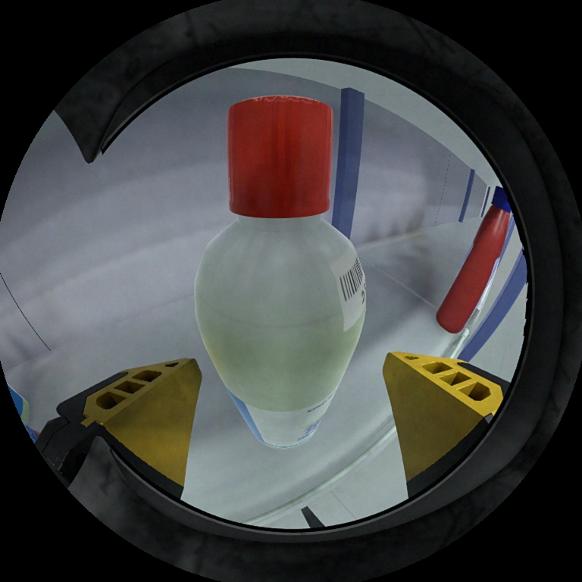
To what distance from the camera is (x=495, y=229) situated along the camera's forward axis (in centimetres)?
14.8

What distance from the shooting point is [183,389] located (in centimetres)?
7.6

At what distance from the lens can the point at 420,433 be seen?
54 mm

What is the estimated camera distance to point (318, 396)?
2.57 inches

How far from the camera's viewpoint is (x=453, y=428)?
3.9 centimetres

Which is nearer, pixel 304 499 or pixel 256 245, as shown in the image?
pixel 256 245

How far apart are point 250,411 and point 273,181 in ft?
0.271

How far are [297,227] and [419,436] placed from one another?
0.086m

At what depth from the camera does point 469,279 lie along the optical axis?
19.1 cm

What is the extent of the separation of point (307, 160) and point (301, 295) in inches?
1.10

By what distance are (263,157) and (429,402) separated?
87 mm

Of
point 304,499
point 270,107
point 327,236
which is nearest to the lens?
point 270,107

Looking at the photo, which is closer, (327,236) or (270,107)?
(270,107)

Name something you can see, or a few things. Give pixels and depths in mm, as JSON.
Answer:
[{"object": "white guard rail", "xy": [301, 497], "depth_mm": 86}, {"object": "red bottle", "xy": [473, 283], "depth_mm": 188}]

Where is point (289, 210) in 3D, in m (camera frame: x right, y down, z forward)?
(0.000, -0.017, 0.040)

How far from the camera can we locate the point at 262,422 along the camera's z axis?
80mm

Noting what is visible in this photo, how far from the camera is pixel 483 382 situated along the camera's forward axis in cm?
4.3

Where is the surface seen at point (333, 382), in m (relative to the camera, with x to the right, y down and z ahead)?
(0.015, 0.031, 0.065)
